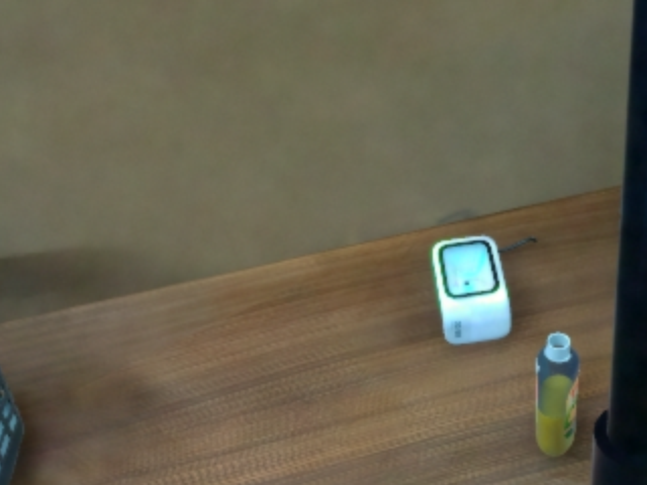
Q: hey which is further back, the white wedge-shaped gadget at x=468, y=310 or the container at x=561, y=401
Answer in a sentence.
A: Looking at the white wedge-shaped gadget at x=468, y=310 and the container at x=561, y=401, the one further back is the white wedge-shaped gadget.
Q: Please tell me the depth of the spot at pixel x=332, y=399 as seen from the camera. Answer in a sentence.
A: The range from the camera to the spot at pixel x=332, y=399 is 97.1 cm.
Q: distance between the container at x=561, y=401 and the white wedge-shaped gadget at x=468, y=310? Answer in a sentence.
A: The distance of the container at x=561, y=401 from the white wedge-shaped gadget at x=468, y=310 is about 21.5 cm.
